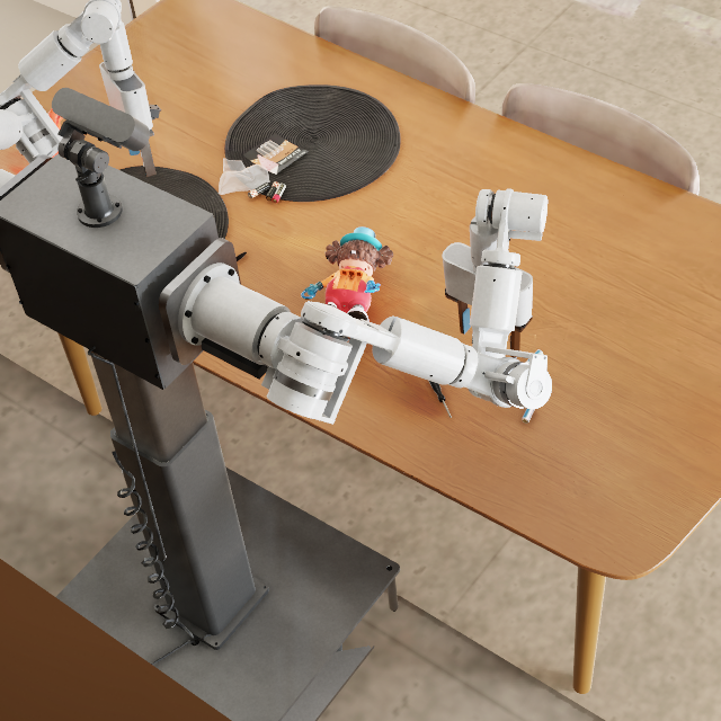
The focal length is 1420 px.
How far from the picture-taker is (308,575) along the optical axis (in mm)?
2976

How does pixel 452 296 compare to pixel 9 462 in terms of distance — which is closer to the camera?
pixel 452 296

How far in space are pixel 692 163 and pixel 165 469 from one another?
1.273m

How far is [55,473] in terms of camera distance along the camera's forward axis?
3576 millimetres

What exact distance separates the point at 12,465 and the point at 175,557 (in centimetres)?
104.5

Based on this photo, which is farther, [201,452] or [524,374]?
[201,452]

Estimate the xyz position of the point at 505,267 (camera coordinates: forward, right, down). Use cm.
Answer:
(220.7, 22.5, -14.5)

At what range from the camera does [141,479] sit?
8.359 feet

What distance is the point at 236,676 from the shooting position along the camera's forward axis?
283.2cm

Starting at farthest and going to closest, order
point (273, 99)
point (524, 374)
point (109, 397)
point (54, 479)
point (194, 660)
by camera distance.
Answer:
point (54, 479)
point (273, 99)
point (194, 660)
point (109, 397)
point (524, 374)

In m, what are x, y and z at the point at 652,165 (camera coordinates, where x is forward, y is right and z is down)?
(3.047, 0.628, -0.420)

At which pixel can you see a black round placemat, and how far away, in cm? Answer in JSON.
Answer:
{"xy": [350, 126], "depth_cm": 314.2}

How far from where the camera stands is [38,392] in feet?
12.338

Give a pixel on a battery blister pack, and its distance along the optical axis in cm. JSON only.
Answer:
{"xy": [272, 158], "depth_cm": 308.9}

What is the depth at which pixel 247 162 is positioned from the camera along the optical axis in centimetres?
308.7

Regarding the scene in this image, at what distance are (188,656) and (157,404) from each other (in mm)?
731

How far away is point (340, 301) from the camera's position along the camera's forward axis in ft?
8.859

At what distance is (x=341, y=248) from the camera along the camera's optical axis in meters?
2.770

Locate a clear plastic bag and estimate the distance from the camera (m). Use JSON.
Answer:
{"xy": [232, 174], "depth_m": 3.054}

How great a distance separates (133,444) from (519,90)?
127.3cm
